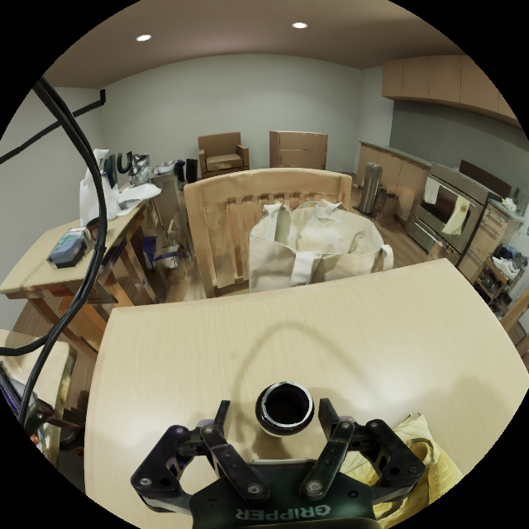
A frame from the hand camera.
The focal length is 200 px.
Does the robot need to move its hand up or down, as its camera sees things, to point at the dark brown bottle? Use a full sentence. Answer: As shown by the wrist cam, the gripper reaches the dark brown bottle in aim by moving down.
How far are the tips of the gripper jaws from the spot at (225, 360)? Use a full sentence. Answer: From the end effector fingertips to the spot at (225, 360) it is 98 millimetres.
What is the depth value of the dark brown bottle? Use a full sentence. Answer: The estimated depth of the dark brown bottle from the camera is 170 millimetres.
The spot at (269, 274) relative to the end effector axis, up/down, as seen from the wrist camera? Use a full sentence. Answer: In the gripper frame, the vertical correction needed to align with the spot at (269, 274) is 127 millimetres up.
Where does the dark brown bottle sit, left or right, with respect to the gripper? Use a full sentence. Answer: To reach the dark brown bottle, the hand has to go right.
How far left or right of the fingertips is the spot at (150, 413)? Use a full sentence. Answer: The arm's lateral step to align the jaws with the spot at (150, 413) is 141 millimetres to the left.
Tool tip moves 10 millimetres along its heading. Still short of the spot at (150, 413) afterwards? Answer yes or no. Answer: Yes
